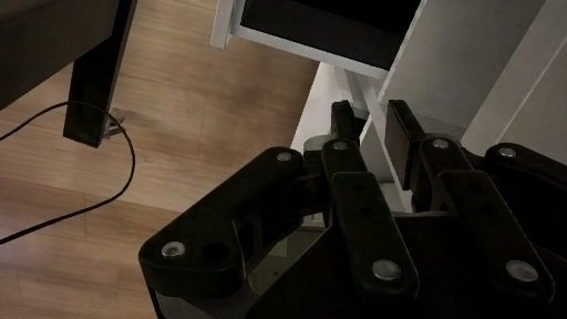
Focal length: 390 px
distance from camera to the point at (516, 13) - 37.2 centimetres.
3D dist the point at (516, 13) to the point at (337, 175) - 36.8 centimetres.
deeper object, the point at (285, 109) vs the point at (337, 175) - The point at (285, 109).
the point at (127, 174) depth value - 97.3 centimetres.
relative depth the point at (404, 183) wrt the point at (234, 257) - 5.6 centimetres.
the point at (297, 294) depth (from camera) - 8.0 centimetres.
